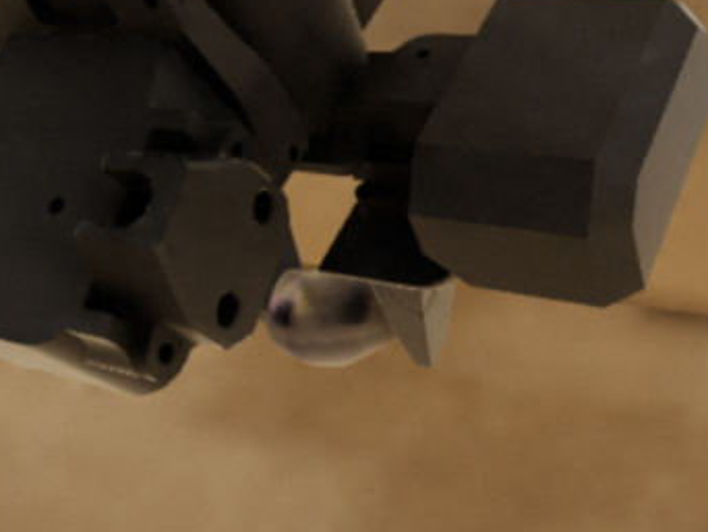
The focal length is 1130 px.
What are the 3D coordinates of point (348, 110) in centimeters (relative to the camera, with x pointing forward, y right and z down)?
(22.9, -0.1, -3.2)

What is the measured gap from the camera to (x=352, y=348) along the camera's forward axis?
0.288 meters

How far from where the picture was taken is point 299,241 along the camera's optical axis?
15.59 inches

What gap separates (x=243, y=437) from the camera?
36.4 centimetres

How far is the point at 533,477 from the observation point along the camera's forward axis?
31.8cm

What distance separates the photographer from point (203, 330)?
6.94 inches

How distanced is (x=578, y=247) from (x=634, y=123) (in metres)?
0.023

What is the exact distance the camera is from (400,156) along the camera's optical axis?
9.01 inches

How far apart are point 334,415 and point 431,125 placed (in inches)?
6.73

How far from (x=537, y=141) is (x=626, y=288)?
0.030 meters

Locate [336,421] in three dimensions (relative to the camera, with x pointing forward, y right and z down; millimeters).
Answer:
(355, -6, 48)

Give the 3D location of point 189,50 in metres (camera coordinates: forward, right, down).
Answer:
(0.193, -0.028, -0.037)

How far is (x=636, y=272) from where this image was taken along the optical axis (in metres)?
0.196

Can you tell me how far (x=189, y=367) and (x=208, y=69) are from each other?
21.4cm

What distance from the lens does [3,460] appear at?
15.59 inches

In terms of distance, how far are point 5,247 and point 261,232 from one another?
45mm

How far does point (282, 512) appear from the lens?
1.113ft

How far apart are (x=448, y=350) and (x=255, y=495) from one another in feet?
0.244
